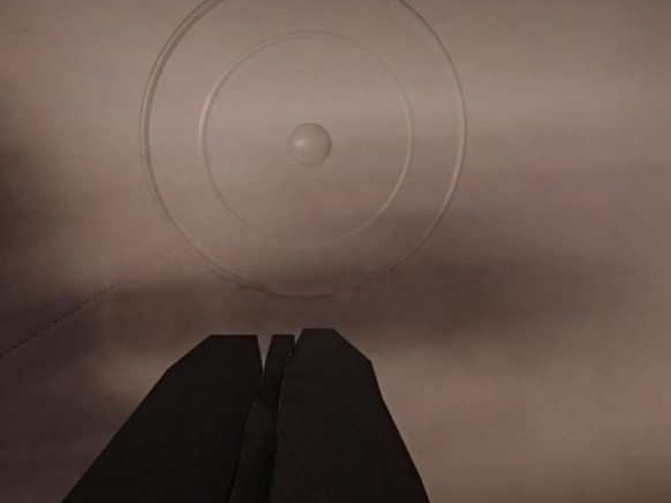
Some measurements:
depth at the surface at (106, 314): 13.4 cm
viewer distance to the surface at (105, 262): 13.1 cm
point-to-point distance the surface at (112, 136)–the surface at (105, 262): 2.3 cm
